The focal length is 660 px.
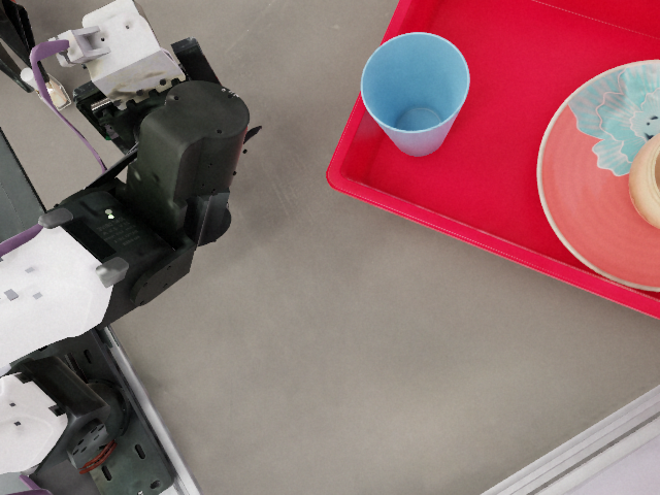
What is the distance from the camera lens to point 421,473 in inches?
25.01

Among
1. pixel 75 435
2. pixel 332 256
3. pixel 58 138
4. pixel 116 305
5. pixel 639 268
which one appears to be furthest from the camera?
pixel 58 138

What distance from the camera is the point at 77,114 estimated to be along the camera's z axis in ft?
2.431

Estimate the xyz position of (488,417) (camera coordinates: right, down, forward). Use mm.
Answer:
(152, 163, 634)

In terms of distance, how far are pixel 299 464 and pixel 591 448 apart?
292 mm

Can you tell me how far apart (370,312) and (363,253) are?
6.1 centimetres

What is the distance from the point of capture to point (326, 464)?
0.649 m

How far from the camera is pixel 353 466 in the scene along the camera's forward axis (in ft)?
2.117

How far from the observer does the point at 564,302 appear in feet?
2.093

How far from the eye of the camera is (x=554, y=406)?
0.626m

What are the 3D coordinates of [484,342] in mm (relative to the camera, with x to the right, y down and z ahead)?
(150, 93, 644)

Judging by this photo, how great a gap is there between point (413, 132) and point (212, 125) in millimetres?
182

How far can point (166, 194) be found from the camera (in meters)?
0.445

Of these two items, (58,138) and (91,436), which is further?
(58,138)

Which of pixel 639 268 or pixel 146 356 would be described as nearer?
pixel 639 268

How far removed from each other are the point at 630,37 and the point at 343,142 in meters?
0.314

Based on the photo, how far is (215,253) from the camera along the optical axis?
27.38 inches

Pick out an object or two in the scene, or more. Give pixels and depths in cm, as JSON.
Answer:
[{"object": "blue cup", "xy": [422, 65], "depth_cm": 60.0}]
